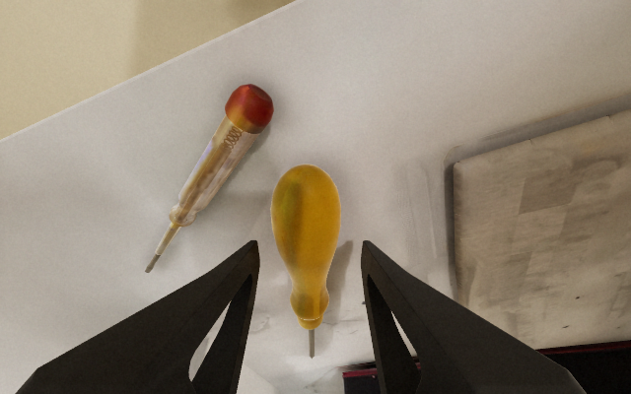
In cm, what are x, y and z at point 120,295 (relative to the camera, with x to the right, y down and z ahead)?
(-12.7, 6.4, 16.6)

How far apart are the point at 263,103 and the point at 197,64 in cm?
2.7

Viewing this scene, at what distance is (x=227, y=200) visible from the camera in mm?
117

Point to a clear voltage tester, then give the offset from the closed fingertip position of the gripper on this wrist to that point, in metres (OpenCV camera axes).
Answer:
[214, 163], offset (-0.033, -0.037, -0.027)

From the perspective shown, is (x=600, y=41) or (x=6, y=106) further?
(x=6, y=106)

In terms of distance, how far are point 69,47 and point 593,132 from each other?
108.8 centimetres

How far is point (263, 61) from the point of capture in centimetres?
8.2

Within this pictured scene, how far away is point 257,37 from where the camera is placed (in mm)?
78

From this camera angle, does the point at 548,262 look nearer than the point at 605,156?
No

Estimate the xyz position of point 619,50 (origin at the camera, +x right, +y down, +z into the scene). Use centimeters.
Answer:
(9.5, -4.6, 8.0)

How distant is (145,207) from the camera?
0.392ft

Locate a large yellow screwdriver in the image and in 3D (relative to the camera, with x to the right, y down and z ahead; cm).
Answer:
(311, 216), at (-0.2, 0.7, 8.7)

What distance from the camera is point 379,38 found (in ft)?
0.255

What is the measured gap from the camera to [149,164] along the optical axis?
10.5 centimetres

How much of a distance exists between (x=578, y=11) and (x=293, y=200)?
100 mm

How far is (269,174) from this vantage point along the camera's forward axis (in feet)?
0.355

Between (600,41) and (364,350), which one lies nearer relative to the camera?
(600,41)

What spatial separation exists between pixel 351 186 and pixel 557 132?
77mm

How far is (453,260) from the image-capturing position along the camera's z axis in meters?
0.144
